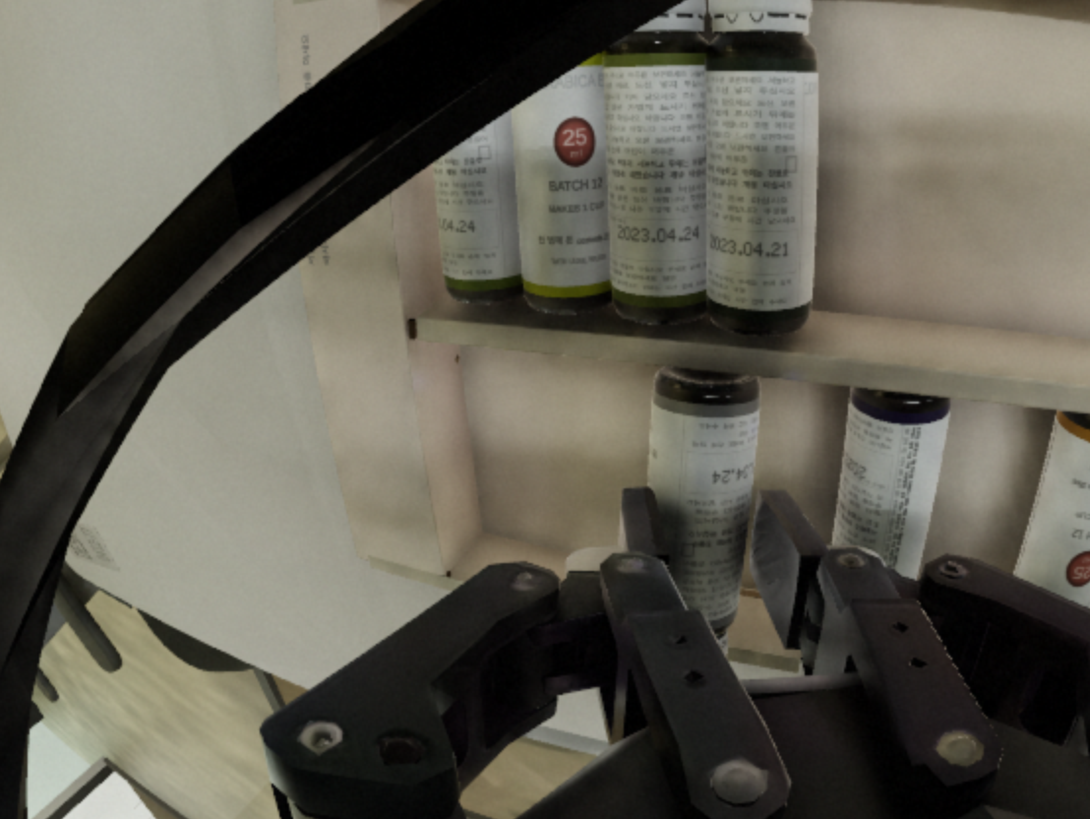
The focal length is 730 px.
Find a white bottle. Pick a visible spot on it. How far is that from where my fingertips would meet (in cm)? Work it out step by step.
Where the fingertips would meet: at (697, 526), depth ~ 16.7 cm
White bottle: at (644, 89), depth ~ 14.6 cm
Ahead = object depth - fingertip depth = 14.6 - 16.7 = -2.1 cm
Right of the fingertips ~ -1.4 cm
Down from the fingertips ~ -9.5 cm
Total distance = sqrt(ahead**2 + right**2 + down**2) = sqrt((-2.1)**2 + (-1.4)**2 + (-9.5)**2) = 9.8 cm
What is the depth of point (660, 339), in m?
0.165
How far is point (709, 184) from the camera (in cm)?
15.3
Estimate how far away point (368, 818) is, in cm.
6.8
